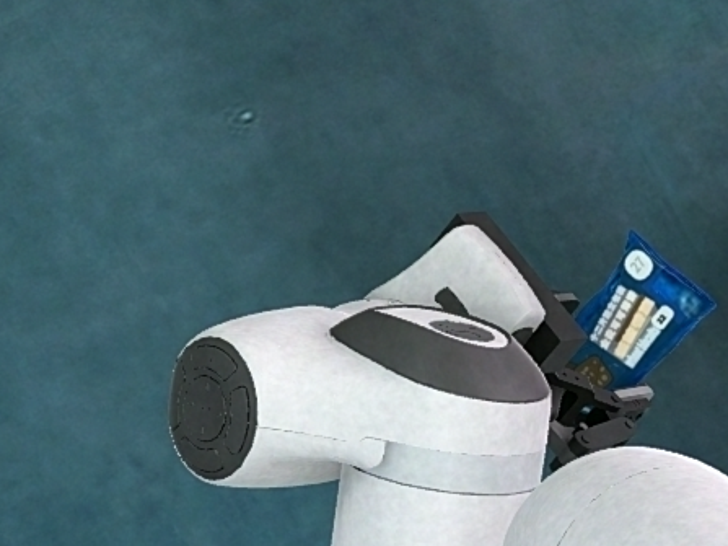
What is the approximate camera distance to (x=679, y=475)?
55.54 inches

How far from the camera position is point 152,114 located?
2192 mm

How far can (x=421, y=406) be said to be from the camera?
63.99 inches

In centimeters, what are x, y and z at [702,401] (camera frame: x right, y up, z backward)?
(20.6, -7.8, -210.7)

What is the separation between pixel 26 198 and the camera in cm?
218.0

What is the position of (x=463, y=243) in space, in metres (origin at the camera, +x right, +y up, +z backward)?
(0.050, 0.015, -1.754)

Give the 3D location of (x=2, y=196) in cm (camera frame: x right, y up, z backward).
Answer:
(-22.7, 4.8, -218.2)

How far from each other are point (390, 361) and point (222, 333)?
8.4cm

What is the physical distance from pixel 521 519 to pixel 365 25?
789mm

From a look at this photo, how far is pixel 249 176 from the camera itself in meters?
2.17

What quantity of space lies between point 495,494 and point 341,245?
0.54 m

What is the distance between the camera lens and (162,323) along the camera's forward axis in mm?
2148

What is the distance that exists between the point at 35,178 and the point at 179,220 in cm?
9.7

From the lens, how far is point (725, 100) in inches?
85.31

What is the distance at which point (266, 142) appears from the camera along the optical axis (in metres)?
2.18

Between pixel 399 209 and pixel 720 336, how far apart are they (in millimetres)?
215

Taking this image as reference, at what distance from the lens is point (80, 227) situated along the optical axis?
2172 mm
